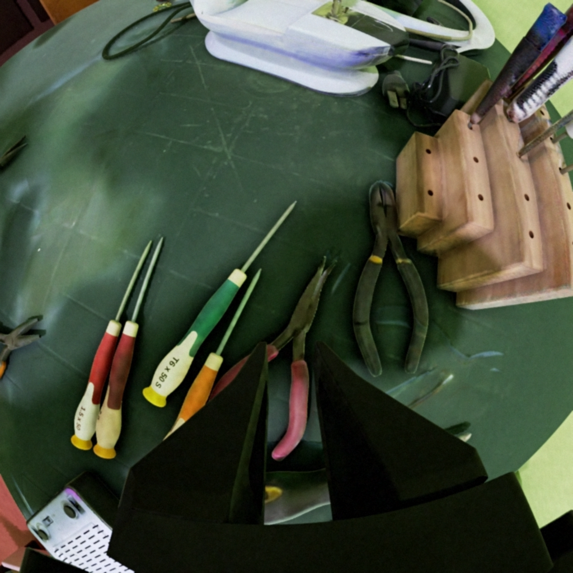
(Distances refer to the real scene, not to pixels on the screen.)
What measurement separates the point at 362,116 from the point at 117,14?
343 mm

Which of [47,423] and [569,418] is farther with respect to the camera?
[569,418]

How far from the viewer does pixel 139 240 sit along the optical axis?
15.6 cm

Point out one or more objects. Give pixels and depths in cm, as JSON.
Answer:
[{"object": "red screwdriver", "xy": [123, 353], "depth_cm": 13.7}, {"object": "red handled pliers", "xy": [309, 308], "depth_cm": 14.8}, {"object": "green white screwdriver", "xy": [169, 366], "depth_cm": 13.3}, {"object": "cutting pliers", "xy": [409, 273], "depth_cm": 15.1}]

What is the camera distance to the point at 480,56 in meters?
0.202

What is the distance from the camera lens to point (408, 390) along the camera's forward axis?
0.491ft

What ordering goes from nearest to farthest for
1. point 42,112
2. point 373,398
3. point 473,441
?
1. point 373,398
2. point 473,441
3. point 42,112

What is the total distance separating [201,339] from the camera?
5.54 inches

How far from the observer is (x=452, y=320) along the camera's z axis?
0.156 m

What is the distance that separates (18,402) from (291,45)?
320mm

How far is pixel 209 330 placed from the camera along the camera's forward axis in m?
0.143

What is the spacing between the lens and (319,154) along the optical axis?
0.551ft

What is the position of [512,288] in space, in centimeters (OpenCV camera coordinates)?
(10.8, 0.1, 10.7)

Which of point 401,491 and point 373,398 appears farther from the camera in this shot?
point 373,398

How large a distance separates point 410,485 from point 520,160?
142 millimetres

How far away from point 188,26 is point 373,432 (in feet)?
1.101

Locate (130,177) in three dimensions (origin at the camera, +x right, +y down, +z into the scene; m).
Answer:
(-0.104, -0.072, 0.162)

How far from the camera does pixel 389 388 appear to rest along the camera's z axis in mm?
150
